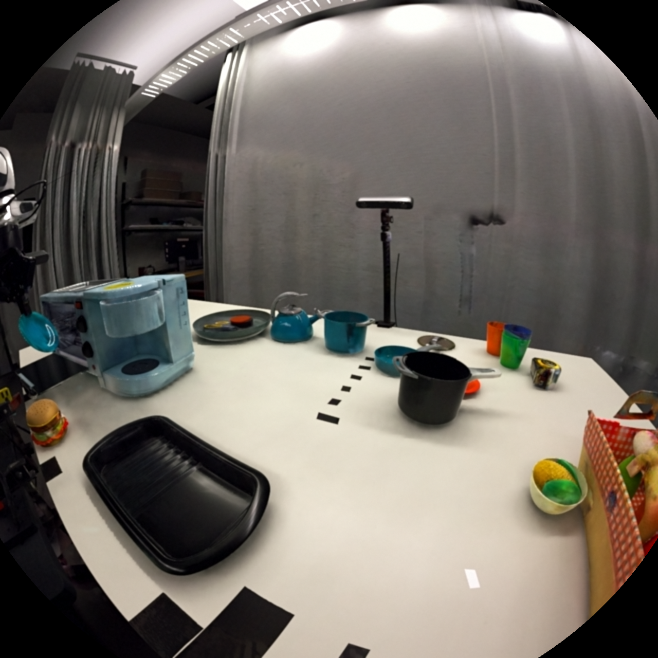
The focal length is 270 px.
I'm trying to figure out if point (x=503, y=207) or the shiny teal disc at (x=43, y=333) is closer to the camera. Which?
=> The shiny teal disc at (x=43, y=333)
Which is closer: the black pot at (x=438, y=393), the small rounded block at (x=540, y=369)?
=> The black pot
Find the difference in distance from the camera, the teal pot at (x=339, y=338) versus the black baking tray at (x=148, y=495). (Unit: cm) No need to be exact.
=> About 41cm
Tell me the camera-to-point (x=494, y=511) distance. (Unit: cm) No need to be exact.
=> About 21cm
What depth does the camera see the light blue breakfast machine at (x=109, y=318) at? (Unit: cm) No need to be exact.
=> About 32cm
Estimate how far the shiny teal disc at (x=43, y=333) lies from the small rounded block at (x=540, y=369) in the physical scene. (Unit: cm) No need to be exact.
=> About 101cm
